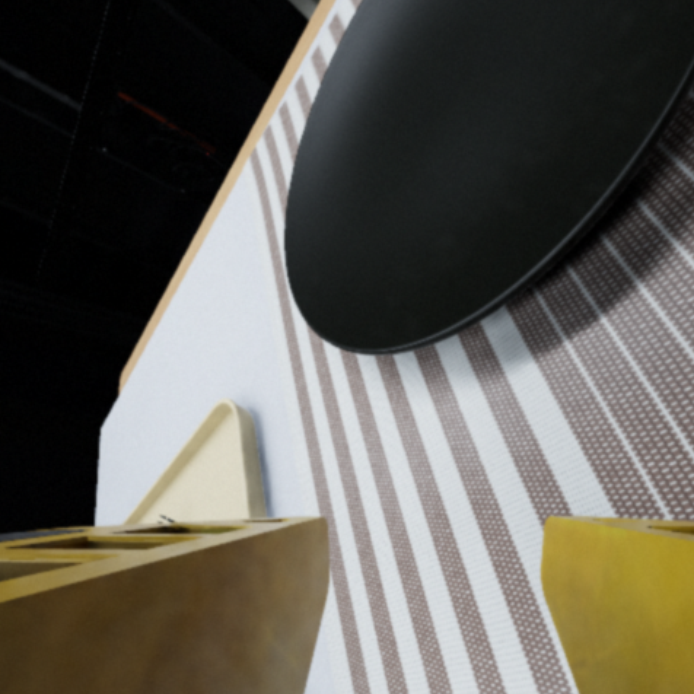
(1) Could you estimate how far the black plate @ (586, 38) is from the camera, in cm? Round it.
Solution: 14 centimetres
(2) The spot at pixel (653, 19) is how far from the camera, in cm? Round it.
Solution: 12 centimetres
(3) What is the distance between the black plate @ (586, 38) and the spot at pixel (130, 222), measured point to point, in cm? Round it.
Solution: 172 centimetres
